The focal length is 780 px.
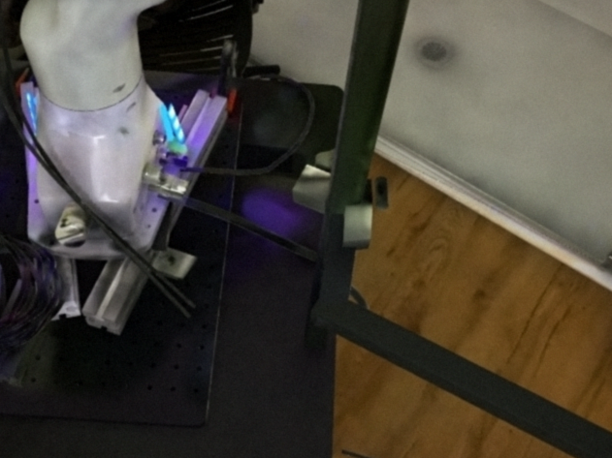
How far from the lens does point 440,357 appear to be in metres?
0.582

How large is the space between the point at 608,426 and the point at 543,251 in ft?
1.398

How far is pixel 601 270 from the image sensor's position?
182.8 centimetres

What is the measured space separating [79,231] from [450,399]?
3.541 ft

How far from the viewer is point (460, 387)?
571 mm

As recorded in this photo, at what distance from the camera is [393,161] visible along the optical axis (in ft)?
6.382

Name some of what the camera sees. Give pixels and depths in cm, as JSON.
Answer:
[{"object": "coil", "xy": [22, 297], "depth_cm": 80.4}]

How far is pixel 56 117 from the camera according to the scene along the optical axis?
2.651 ft

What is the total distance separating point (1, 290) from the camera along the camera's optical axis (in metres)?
0.848

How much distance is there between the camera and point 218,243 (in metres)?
0.944

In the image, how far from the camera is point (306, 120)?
1062 millimetres

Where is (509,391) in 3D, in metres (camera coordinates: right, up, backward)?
(0.149, -0.119, -0.569)

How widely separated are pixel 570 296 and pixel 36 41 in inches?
55.95

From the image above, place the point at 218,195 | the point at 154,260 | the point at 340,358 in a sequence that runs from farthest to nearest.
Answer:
the point at 340,358 → the point at 218,195 → the point at 154,260

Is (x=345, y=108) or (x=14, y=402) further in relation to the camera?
(x=14, y=402)

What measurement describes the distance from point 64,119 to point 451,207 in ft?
4.101

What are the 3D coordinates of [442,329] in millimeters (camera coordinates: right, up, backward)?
(306, -226, -1735)

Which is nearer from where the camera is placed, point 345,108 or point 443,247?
point 345,108
